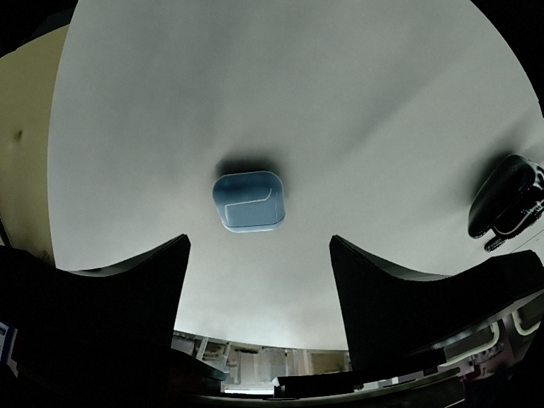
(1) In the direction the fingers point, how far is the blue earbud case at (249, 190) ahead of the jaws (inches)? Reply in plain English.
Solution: In the pointing direction, the distance still to close between the jaws and the blue earbud case at (249, 190) is 0.8 inches.
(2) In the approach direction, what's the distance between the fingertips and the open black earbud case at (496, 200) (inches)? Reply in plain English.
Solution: The fingertips would come level with the open black earbud case at (496, 200) after a forward move of 0.3 inches.
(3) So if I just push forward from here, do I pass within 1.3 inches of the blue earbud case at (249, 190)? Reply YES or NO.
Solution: YES
